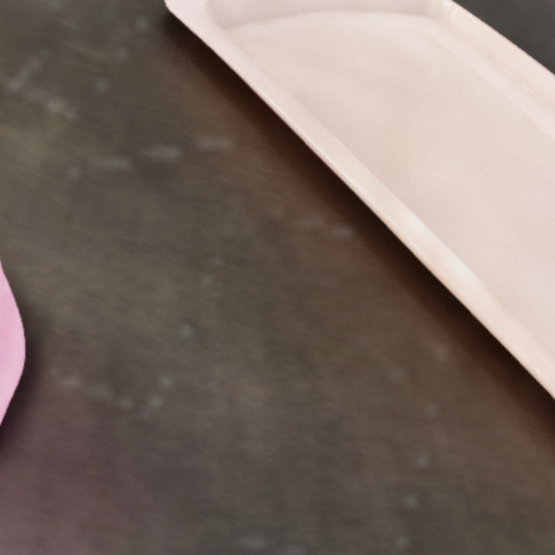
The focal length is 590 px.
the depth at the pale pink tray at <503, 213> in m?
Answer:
0.146
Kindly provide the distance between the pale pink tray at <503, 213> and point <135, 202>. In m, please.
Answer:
0.094
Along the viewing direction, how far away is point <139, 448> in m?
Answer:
0.081
